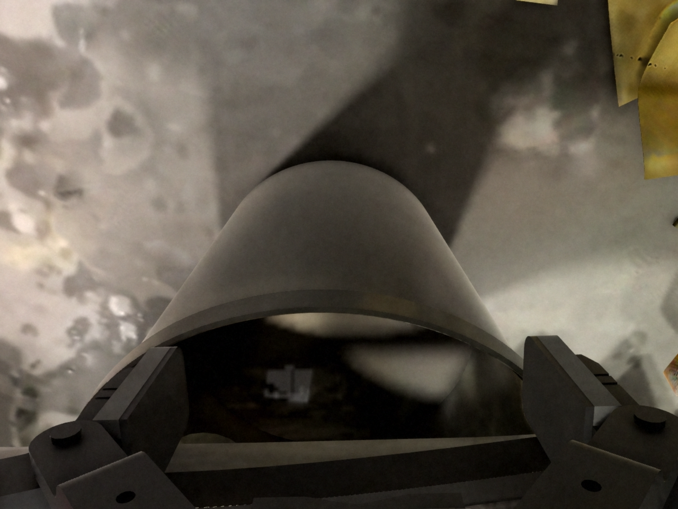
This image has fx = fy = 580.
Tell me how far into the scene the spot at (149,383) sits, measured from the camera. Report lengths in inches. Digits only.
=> 4.8
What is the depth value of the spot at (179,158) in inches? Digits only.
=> 14.7
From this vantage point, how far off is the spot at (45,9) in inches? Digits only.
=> 13.0
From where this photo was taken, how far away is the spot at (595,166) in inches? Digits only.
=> 14.8
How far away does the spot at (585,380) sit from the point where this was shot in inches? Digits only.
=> 4.6
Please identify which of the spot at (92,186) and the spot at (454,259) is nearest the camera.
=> spot at (454,259)
